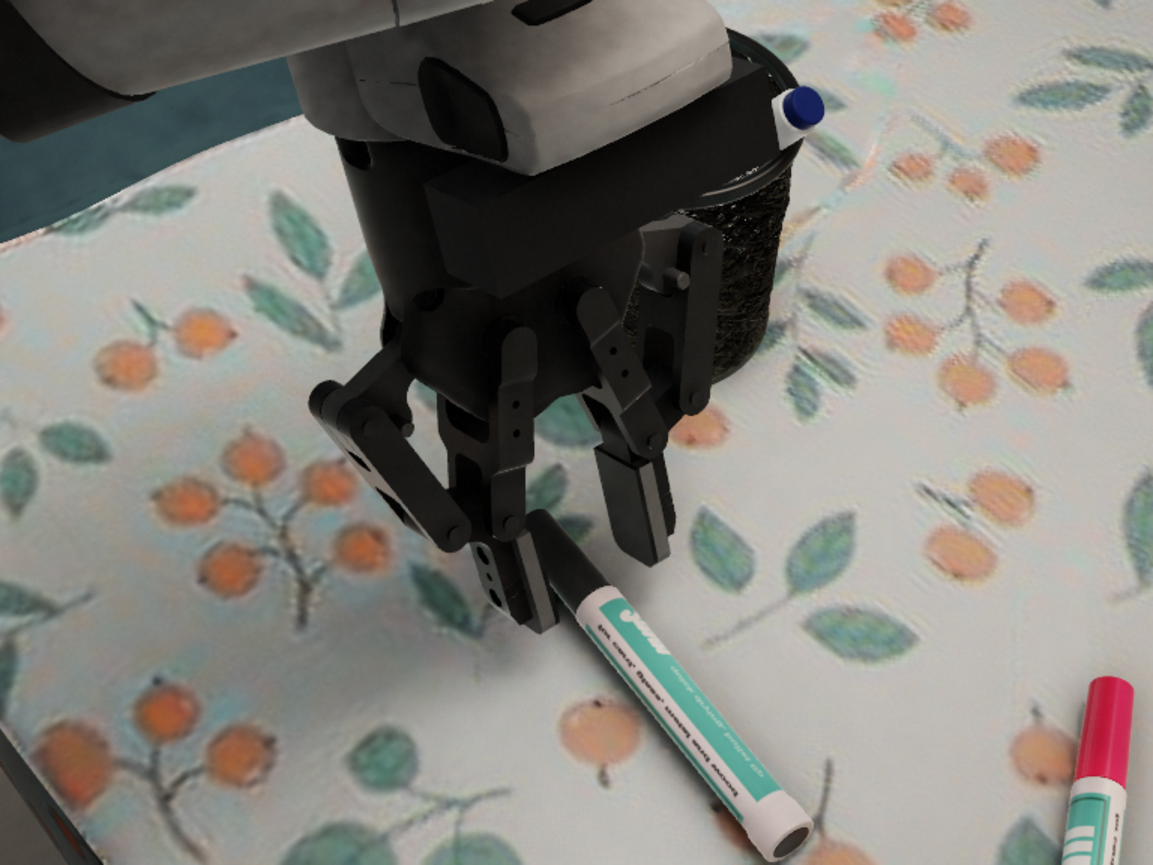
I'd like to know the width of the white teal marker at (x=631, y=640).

16 mm

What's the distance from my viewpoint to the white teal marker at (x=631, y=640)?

672 mm

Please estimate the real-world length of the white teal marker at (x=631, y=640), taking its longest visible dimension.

103 mm

